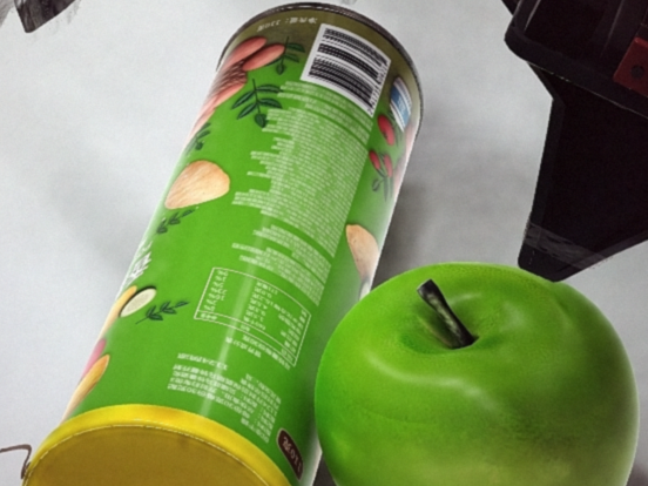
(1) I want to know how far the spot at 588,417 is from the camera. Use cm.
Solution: about 51.7 centimeters
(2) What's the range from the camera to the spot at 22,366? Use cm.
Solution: about 68.4 centimeters
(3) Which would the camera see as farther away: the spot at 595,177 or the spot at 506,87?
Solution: the spot at 506,87
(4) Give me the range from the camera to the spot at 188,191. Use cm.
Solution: about 61.5 centimeters
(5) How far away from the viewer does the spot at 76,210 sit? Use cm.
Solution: about 75.3 centimeters
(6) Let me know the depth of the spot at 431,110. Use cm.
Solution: about 75.1 centimeters
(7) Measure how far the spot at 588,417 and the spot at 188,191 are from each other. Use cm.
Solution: about 15.1 centimeters
